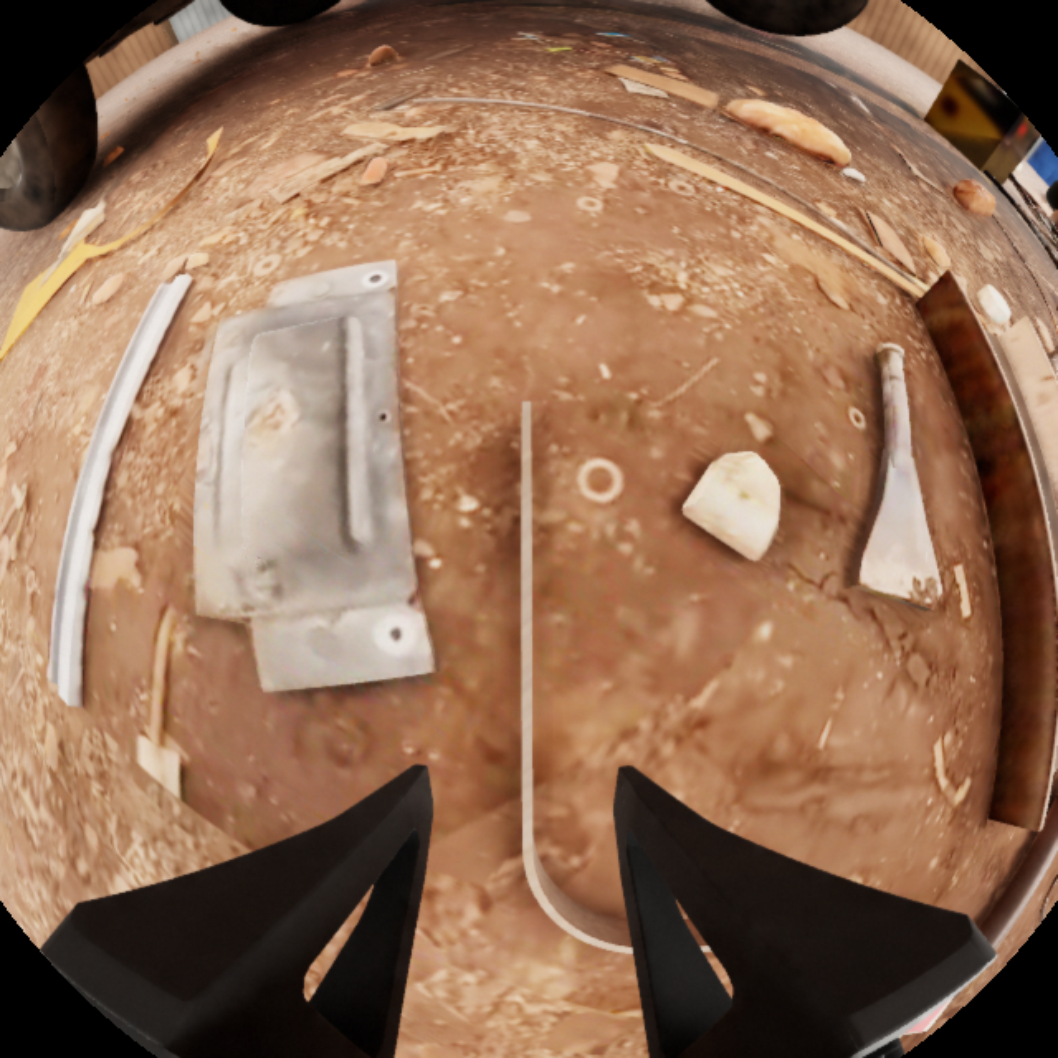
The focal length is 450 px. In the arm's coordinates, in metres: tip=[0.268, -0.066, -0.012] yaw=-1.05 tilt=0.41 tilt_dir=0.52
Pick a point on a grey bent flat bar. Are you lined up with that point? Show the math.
Grey bent flat bar: at (541, 886)
Where the gripper would land: (524, 754)
Gap right in the image ≈ 0.005 m
Gap up in the image ≈ -0.046 m
Image right, in the arm's axes = (cos(yaw), sin(yaw)) = (cos(-1.05), sin(-1.05)) = (0.498, -0.867)
Image up, in the arm's axes = (-sin(yaw), cos(yaw)) = (0.867, 0.498)
Move = gap right × image right + gap up × image up = 0.005 × (0.498, -0.867) + (-0.046) × (0.867, 0.498) = (-0.037, -0.027) m
New position = tip + move = (0.268, -0.066) + (-0.037, -0.027) = (0.231, -0.093) m
Length of the move = √((-0.037)² + (-0.027)²) = 0.046 m
Lined up (within 0.02 m)? 0.046 ≥ 0.02, so no
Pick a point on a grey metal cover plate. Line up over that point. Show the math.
Grey metal cover plate: at (331, 427)
Where the gripper would land: (524, 754)
Gap right in the image ≈ -0.067 m
Gap up in the image ≈ 0.102 m
Image right, in the arm's axes = (cos(yaw), sin(yaw)) = (cos(-1.05), sin(-1.05)) = (0.498, -0.867)
Image up, in the arm's axes = (-sin(yaw), cos(yaw)) = (0.867, 0.498)
Move = gap right × image right + gap up × image up = -0.067 × (0.498, -0.867) + 0.102 × (0.867, 0.498) = (0.055, 0.109) m
New position = tip + move = (0.268, -0.066) + (0.055, 0.109) = (0.323, 0.043) m
Length of the move = √(0.055² + 0.109²) = 0.122 m
Lined up to begin with (within 0.02 m)? 0.122 ≥ 0.02, so no
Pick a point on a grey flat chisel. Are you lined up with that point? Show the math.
Grey flat chisel: at (906, 548)
Where the gripper would land: (524, 754)
Gap right in the image ≈ 0.163 m
Gap up in the image ≈ 0.062 m
Image right, in the arm's axes = (cos(yaw), sin(yaw)) = (cos(-1.05), sin(-1.05)) = (0.498, -0.867)
Image up, in the arm's axes = (-sin(yaw), cos(yaw)) = (0.867, 0.498)
Move = gap right × image right + gap up × image up = 0.163 × (0.498, -0.867) + 0.062 × (0.867, 0.498) = (0.135, -0.110) m
New position = tip + move = (0.268, -0.066) + (0.135, -0.110) = (0.403, -0.176) m
Length of the move = √(0.135² + (-0.110)²) = 0.174 m
Lined up (within 0.02 m)? 0.174 ≥ 0.02, so no
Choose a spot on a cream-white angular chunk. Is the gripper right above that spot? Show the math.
Cream-white angular chunk: at (746, 488)
Where the gripper would land: (524, 754)
Gap right in the image ≈ 0.078 m
Gap up in the image ≈ 0.083 m
Image right, in the arm's axes = (cos(yaw), sin(yaw)) = (cos(-1.05), sin(-1.05)) = (0.498, -0.867)
Image up, in the arm's axes = (-sin(yaw), cos(yaw)) = (0.867, 0.498)
Move = gap right × image right + gap up × image up = 0.078 × (0.498, -0.867) + 0.083 × (0.867, 0.498) = (0.111, -0.026) m
New position = tip + move = (0.268, -0.066) + (0.111, -0.026) = (0.379, -0.092) m
Length of the move = √(0.111² + (-0.026)²) = 0.114 m
Lined up (within 0.02 m)? 0.114 ≥ 0.02, so no
